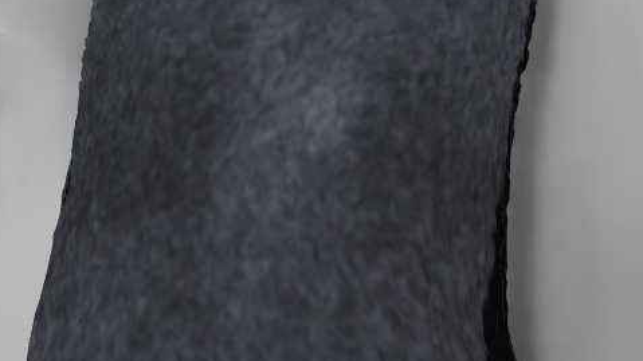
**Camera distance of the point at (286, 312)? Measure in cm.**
13.6 cm

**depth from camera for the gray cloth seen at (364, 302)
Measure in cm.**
13.6 cm

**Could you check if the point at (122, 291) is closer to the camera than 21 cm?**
Yes

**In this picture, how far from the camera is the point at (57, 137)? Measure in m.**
0.204 m

